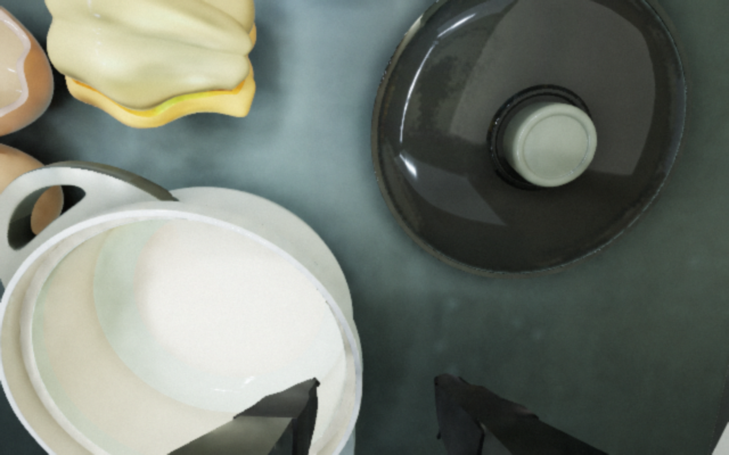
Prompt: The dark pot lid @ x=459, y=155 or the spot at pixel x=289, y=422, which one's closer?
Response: the spot at pixel x=289, y=422

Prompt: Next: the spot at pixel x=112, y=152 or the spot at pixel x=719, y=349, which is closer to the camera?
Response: the spot at pixel x=112, y=152

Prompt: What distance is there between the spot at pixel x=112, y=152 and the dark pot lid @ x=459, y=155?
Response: 5.2 inches

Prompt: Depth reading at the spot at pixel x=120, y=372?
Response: 7.4 inches

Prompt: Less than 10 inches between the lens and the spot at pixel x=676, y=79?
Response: yep

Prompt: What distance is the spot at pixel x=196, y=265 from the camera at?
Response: 7.4 inches

